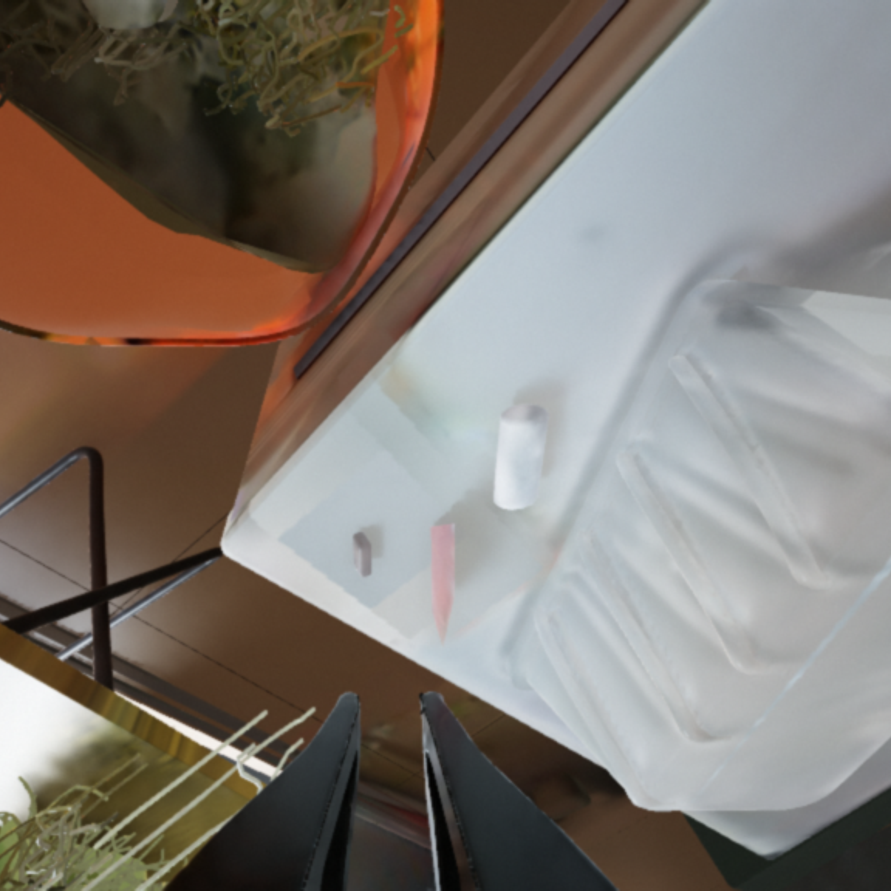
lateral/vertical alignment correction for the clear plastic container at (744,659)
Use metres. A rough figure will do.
right 0.11 meters, up 0.01 meters
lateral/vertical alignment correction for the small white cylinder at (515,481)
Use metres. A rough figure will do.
right 0.05 meters, up 0.05 meters
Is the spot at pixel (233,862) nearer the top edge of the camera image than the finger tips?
no
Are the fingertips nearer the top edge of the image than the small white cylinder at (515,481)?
no
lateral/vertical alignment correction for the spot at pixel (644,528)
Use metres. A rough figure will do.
right 0.11 meters, up 0.03 meters
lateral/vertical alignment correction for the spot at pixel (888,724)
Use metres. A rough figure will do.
right 0.19 meters, down 0.04 meters
